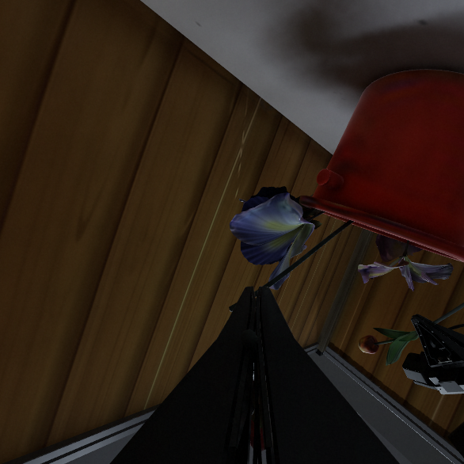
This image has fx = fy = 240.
Operator: gripper pushed 20 centimetres where it points... still short of the blue purple iris at column 272, row 222? Write 1 for yes and 0 for no.
Robot: 0
Operator: From the tips of the fingers, how far is it to the red plastic bucket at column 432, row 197?
Robot: approx 19.5 centimetres
Operator: By how much, and which way, is the blue purple iris at column 272, row 222 off to the side of the gripper?
Robot: About 1.6 centimetres to the right.
